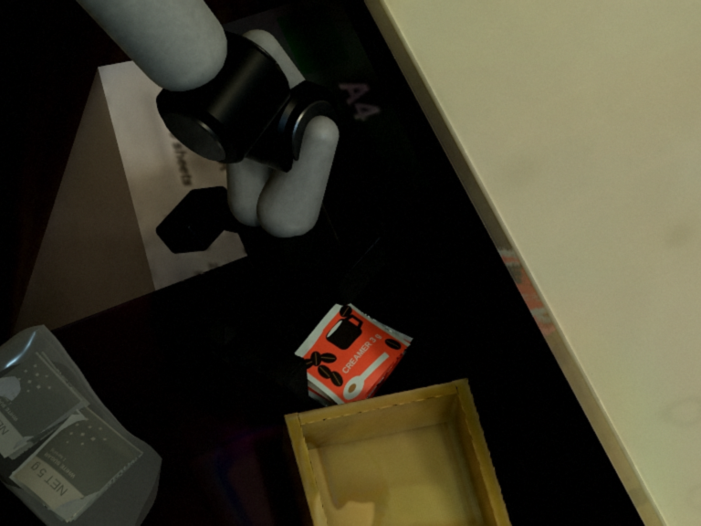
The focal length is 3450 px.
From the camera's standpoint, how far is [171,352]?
226.4cm

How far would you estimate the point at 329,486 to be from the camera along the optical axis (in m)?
2.204

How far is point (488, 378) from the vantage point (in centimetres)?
226.4

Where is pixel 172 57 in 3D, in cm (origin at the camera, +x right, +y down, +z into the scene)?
(-10.5, -12.0, 202.0)

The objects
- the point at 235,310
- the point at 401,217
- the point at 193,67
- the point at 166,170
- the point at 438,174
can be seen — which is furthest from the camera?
the point at 438,174

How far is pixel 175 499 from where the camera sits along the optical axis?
2211 mm

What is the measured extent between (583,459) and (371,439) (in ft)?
0.457

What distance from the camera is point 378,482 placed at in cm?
220.7

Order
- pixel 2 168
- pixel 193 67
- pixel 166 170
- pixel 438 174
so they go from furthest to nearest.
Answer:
1. pixel 2 168
2. pixel 438 174
3. pixel 166 170
4. pixel 193 67

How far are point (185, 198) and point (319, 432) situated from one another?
0.587 feet

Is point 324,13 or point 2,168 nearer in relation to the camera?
point 324,13

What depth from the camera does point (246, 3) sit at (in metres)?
3.342

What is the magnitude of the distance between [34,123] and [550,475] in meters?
1.149

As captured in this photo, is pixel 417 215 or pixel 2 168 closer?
pixel 417 215

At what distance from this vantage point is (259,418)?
7.357 feet

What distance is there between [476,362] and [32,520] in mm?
310

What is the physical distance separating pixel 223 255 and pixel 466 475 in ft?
1.648

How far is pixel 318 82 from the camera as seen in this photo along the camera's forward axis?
2945 millimetres

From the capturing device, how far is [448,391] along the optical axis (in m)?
2.198

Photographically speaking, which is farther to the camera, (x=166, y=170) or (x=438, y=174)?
(x=438, y=174)

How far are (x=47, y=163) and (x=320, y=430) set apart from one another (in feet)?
3.602

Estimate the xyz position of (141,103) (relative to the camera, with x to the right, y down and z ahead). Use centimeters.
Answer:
(-16.5, -12.5, 271.3)

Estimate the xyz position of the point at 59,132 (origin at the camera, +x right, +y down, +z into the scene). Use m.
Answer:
(-0.275, -0.123, 3.259)
